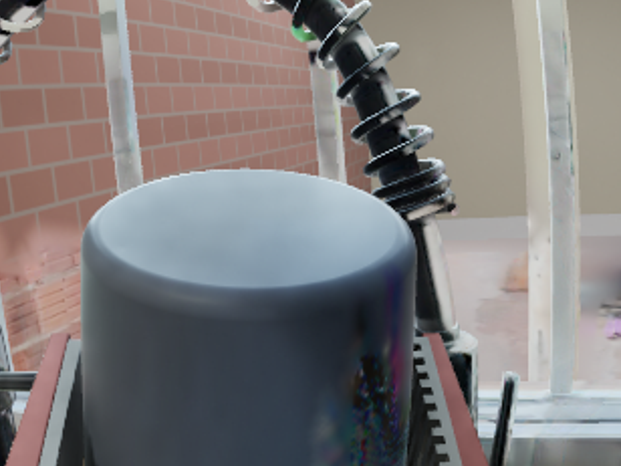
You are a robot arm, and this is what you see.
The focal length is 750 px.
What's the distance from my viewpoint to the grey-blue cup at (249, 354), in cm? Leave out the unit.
10.6
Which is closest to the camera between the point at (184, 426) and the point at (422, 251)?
point at (184, 426)
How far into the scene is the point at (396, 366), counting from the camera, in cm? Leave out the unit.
12.2
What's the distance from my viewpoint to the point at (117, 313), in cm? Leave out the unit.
11.1
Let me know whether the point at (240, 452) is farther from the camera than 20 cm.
No
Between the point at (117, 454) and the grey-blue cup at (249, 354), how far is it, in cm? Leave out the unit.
3.5
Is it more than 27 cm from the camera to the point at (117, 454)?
No
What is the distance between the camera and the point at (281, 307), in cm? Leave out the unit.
10.5
